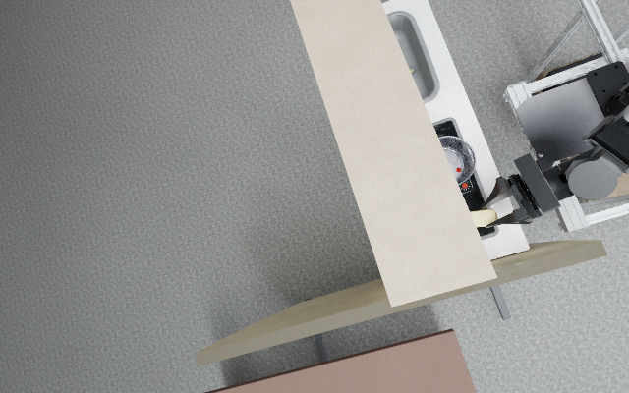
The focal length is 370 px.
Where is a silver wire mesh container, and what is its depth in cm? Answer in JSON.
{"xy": [455, 158], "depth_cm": 81.4}
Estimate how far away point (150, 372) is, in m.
1.660
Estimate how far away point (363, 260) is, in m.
1.507
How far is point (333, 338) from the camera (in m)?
1.497
